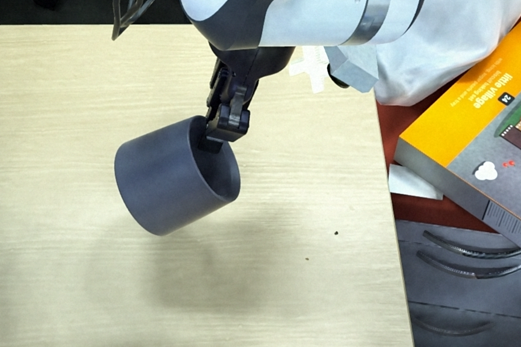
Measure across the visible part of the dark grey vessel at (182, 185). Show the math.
True size: about 9.1 cm
Edge pixels: (155, 130), (199, 219)
Apparent size = sqrt((199 - 155)^2 + (219 - 130)^2) = 99 px
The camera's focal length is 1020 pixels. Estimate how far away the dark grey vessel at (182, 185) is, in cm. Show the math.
Depth = focal length * true size / apparent size = 1020 * 9.1 / 99 = 93.8 cm
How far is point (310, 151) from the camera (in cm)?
109.7
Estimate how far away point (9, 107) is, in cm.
110.4
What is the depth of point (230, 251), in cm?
101.1
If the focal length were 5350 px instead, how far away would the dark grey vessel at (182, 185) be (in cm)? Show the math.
Depth = focal length * true size / apparent size = 5350 * 9.1 / 99 = 491.8 cm
